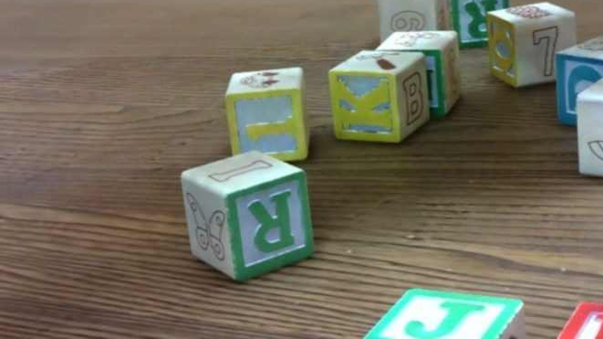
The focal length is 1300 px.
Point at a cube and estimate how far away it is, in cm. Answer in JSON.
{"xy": [281, 123], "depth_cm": 50.9}
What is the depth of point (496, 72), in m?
0.597
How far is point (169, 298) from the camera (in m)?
0.403
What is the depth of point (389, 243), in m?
0.427
